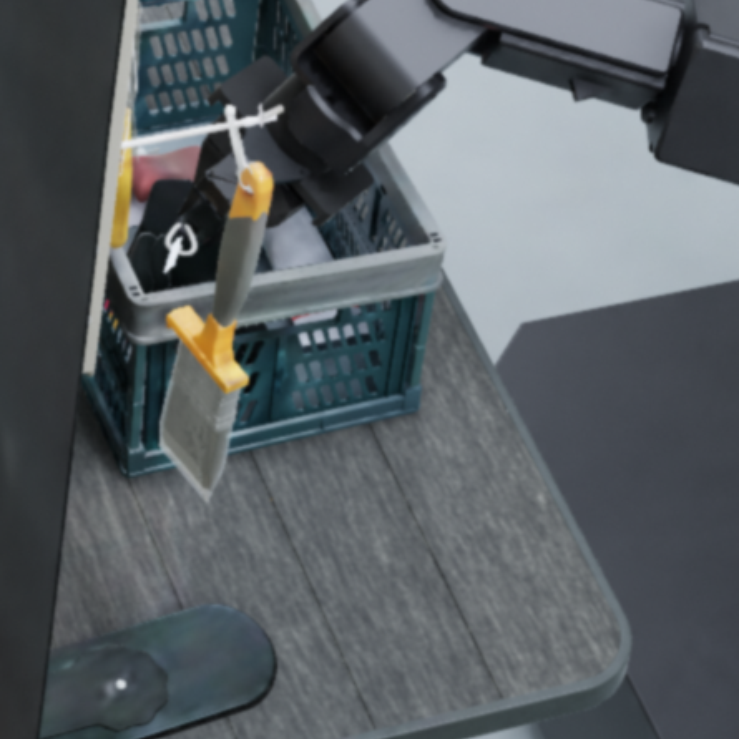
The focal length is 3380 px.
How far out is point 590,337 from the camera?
9.444 feet

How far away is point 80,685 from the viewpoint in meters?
1.963

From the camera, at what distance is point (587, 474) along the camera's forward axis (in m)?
2.772

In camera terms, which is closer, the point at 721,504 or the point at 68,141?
the point at 68,141

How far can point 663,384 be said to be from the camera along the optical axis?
9.347 feet

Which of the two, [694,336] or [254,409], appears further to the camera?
[694,336]

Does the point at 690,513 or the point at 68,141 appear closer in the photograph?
the point at 68,141

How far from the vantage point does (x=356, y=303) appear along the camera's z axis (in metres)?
2.041

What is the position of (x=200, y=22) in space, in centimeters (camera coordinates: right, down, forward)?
(-11.2, -23.0, 223.6)

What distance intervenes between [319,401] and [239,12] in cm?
29.4

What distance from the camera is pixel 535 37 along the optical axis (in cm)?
195.0

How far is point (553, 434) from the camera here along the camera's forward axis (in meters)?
2.798

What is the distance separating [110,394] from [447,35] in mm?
329

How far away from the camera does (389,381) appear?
2.116m

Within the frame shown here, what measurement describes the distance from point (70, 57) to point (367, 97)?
1.704ft

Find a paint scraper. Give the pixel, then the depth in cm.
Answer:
[208,351], 182.6 cm

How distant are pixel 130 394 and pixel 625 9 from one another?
14.97 inches

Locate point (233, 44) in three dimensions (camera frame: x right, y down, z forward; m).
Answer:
(-0.091, -0.218, 2.262)
